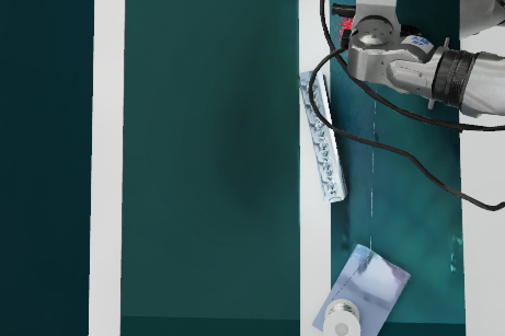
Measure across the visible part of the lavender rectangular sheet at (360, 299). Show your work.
Actual size ≈ 9.5 cm
Opposite edges: (334, 284), (387, 315)
Size in the image = √((387 − 334)² + (315 − 284)²) = 61 px
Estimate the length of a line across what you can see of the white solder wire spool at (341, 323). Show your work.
Actual size ≈ 5.1 cm
Opposite edges: (324, 323), (359, 323)
Size in the image = 359 − 324 = 35 px
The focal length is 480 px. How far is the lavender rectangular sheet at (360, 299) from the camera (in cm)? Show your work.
Distance from the camera = focal length × actual size / size in the image = 480 × 9.5 / 61 = 74.8 cm
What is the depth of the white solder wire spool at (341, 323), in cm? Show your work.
Distance from the camera = focal length × actual size / size in the image = 480 × 5.1 / 35 = 69.9 cm
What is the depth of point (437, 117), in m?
0.777
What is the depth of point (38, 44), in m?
0.845
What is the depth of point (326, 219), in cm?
78.2
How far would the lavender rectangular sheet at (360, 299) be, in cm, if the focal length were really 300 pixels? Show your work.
Distance from the camera = focal length × actual size / size in the image = 300 × 9.5 / 61 = 46.7 cm
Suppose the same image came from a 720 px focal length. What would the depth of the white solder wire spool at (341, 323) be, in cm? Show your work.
Distance from the camera = focal length × actual size / size in the image = 720 × 5.1 / 35 = 104.9 cm
